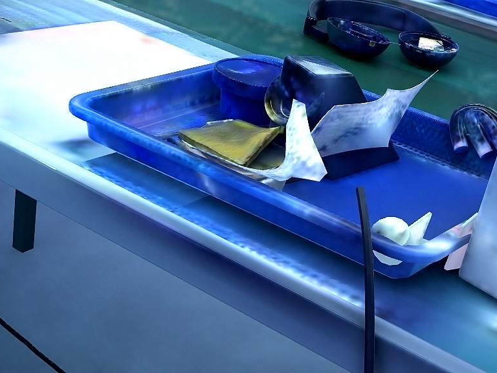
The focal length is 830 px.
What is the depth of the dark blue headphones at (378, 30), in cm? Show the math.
Actual size ≈ 17.0 cm
Edges: (306, 16), (458, 47)
Apparent size = √((458 − 306)² + (47 − 16)²) = 155 px
Depth = focal length × actual size / apparent size = 830 × 17.0 / 155 = 91.0 cm
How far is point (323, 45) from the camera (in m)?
0.897
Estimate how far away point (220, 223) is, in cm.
48.3
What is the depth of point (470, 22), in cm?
110.0
